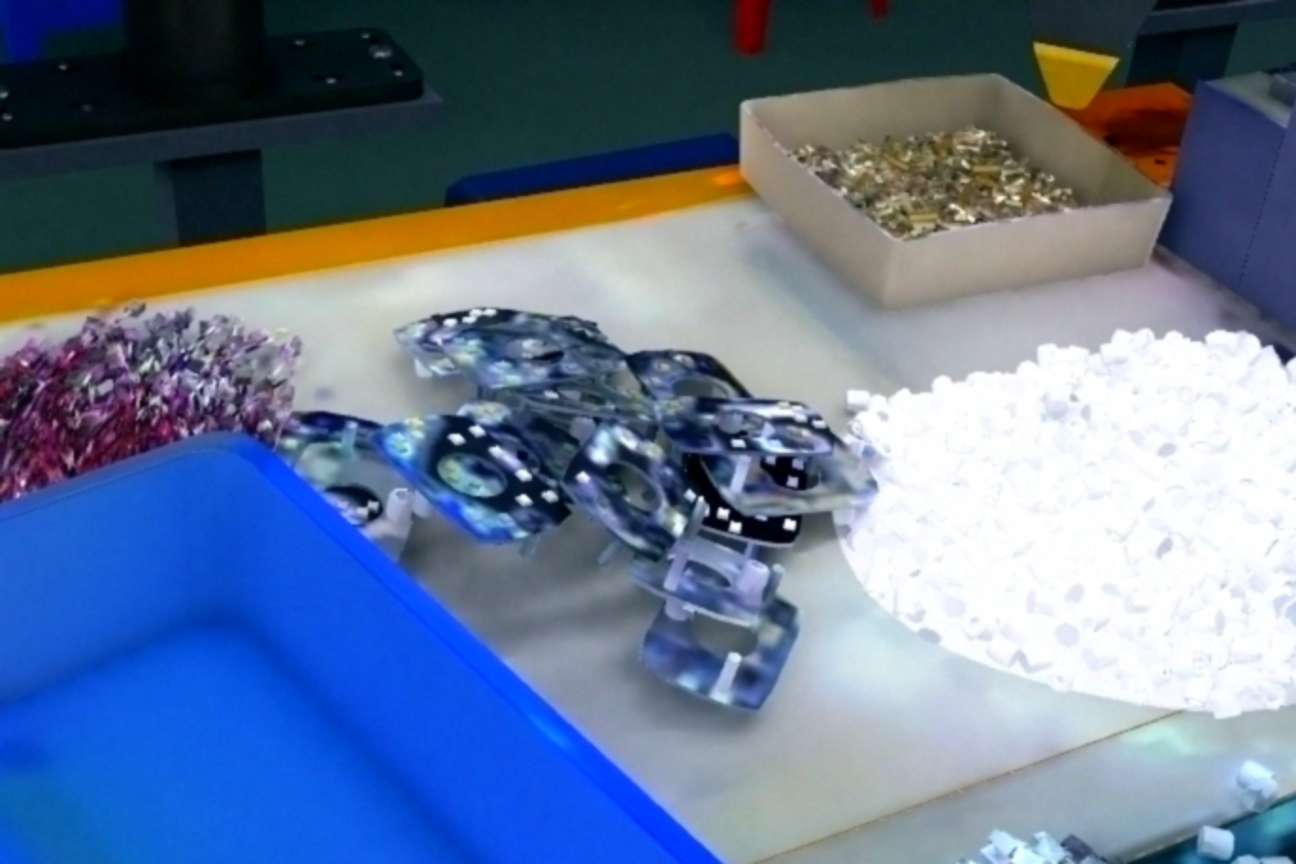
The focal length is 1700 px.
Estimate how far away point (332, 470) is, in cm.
56.5
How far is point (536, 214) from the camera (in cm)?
76.6
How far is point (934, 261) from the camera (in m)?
0.715
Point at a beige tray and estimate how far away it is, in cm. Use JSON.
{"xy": [955, 261], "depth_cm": 72.1}
